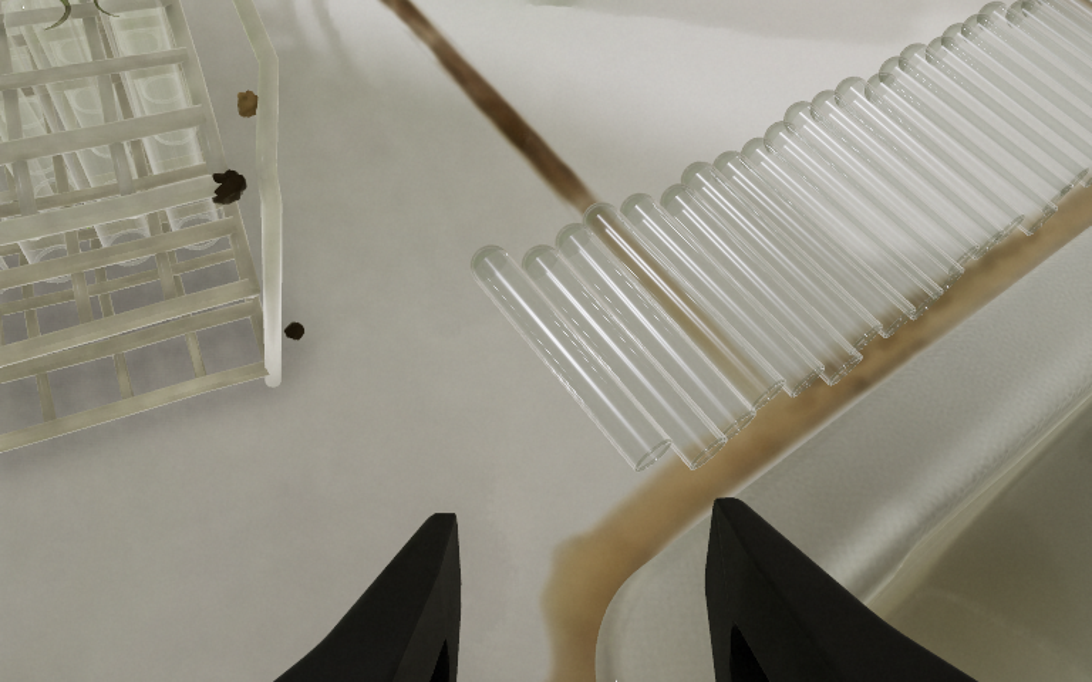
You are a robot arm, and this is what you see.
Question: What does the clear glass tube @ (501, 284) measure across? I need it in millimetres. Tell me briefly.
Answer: Around 11 millimeters, I'd say.

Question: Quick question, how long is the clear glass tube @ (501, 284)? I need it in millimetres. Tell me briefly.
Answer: Roughly 71 millimeters.

